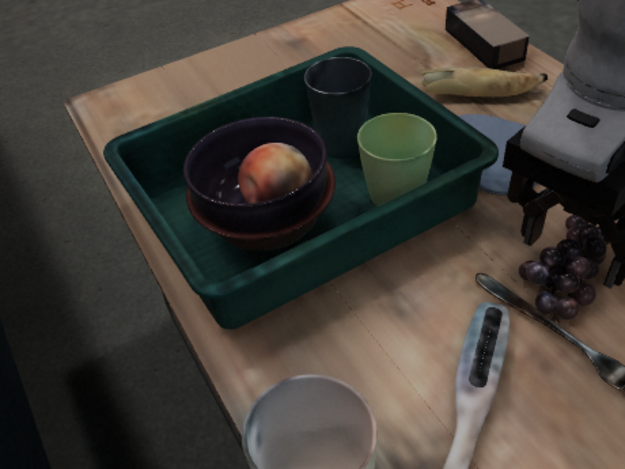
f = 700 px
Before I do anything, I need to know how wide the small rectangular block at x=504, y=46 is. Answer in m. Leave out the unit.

0.07

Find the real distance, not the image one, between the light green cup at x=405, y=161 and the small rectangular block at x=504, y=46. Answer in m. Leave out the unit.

0.33

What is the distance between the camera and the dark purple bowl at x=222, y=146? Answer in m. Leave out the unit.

0.75

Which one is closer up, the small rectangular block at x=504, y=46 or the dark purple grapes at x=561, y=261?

dark purple grapes

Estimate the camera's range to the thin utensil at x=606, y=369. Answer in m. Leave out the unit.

0.59

